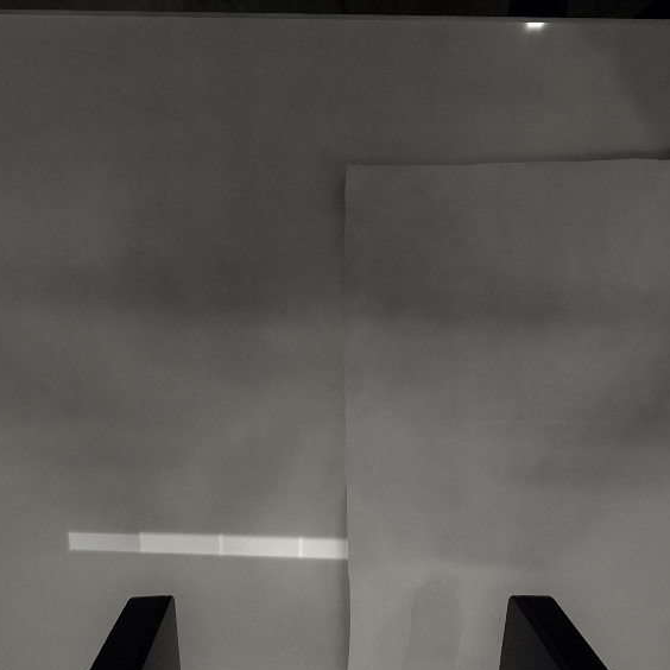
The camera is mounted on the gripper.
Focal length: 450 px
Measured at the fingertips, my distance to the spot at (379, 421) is 3.8 centimetres.
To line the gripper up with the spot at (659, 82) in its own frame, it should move 5.2 centimetres to the right and 9.3 centimetres up.
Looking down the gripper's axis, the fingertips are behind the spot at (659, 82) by 1.4 centimetres.
